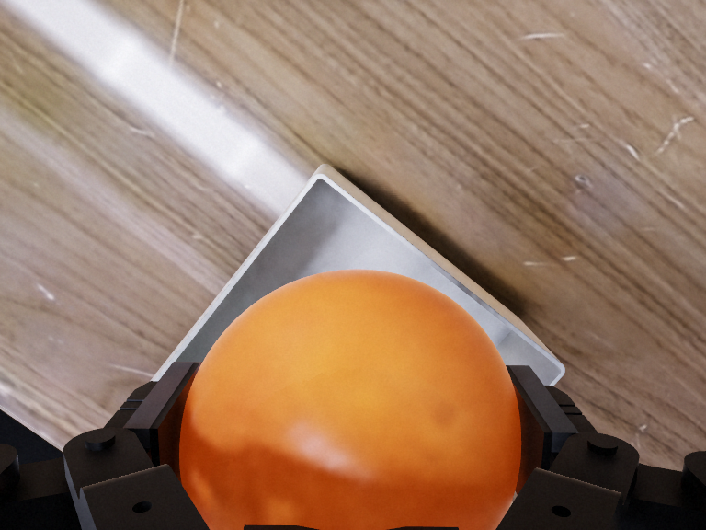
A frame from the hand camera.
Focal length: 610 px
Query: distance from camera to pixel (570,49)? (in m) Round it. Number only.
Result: 0.26
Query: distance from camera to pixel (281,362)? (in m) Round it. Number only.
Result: 0.11
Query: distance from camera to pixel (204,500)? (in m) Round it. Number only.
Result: 0.12
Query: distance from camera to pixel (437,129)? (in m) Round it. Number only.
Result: 0.26
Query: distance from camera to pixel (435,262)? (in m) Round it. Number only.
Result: 0.21
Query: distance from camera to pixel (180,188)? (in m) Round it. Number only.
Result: 0.27
